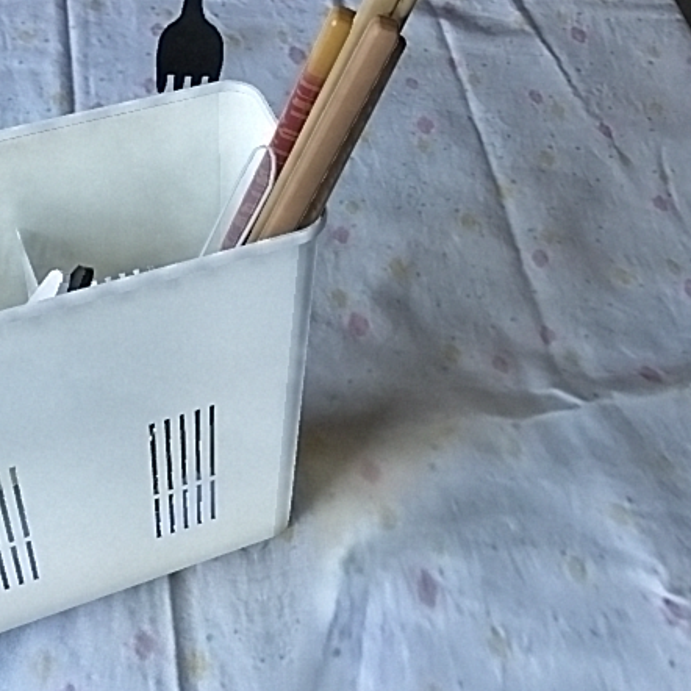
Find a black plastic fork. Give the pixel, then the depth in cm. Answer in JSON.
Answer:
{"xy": [186, 46], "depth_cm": 56.0}

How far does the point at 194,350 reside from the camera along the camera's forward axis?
37.8 cm

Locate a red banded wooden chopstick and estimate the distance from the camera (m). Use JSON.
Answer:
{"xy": [299, 99], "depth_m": 0.331}

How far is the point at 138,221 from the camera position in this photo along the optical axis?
0.42 meters

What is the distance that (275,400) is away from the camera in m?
0.41

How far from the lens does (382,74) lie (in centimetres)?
31.5

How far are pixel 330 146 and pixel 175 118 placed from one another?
0.08 metres

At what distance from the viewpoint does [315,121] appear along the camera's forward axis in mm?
333

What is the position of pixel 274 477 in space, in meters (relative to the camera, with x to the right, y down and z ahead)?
(-0.024, 0.044, 0.452)

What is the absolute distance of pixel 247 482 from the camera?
0.45 metres

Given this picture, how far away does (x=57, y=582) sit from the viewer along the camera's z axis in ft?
1.46

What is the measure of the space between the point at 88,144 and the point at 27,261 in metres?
0.04

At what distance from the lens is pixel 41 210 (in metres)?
0.40

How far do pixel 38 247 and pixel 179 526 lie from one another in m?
0.11

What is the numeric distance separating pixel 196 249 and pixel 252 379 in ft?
0.20

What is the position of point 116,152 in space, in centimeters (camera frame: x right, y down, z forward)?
(-6.7, -5.7, 39.3)

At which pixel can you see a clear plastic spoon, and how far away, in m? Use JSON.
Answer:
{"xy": [261, 171], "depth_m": 0.336}
